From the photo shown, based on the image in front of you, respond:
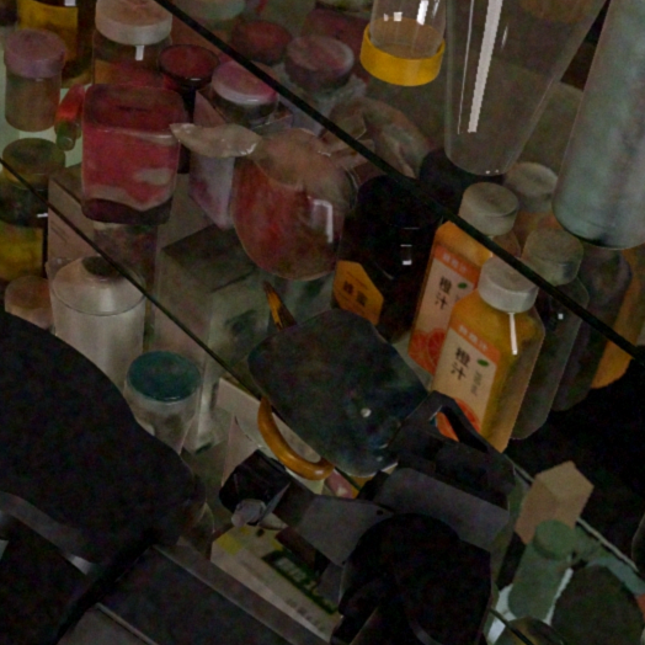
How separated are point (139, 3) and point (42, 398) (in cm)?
81.4

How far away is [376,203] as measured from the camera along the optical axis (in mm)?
1051

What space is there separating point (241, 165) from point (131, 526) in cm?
72.3

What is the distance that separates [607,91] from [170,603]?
0.446m

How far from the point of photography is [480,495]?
0.713 metres

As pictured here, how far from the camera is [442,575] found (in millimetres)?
672

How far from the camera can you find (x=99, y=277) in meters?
1.254

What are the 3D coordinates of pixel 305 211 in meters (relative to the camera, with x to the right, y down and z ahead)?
(-0.013, -0.086, 1.090)

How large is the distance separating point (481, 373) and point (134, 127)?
13.96 inches

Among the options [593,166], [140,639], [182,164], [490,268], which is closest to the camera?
[140,639]

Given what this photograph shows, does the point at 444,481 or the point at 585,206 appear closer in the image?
the point at 444,481

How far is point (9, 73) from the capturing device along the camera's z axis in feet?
4.015

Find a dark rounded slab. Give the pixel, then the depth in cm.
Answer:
[357,420], 98.5 cm

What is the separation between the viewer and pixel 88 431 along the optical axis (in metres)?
0.458

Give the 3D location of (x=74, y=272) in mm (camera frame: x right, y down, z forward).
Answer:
(-222, -45, 1260)

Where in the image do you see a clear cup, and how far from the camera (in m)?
[522,42], 0.769 m

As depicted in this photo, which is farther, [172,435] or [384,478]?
[172,435]

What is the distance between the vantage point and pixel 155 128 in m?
1.123

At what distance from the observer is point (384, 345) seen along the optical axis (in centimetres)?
103.8
